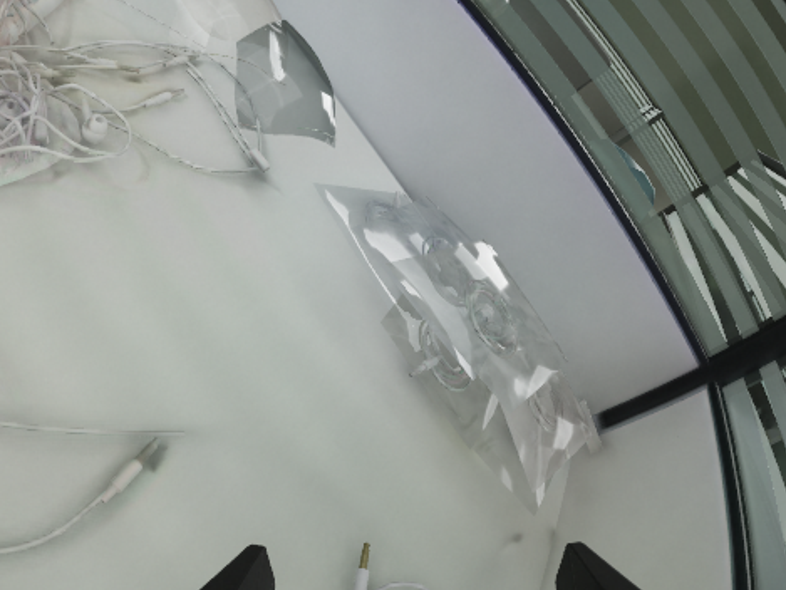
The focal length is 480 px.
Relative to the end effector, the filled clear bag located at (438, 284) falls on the right.
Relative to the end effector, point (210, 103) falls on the left.
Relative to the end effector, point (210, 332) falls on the left.
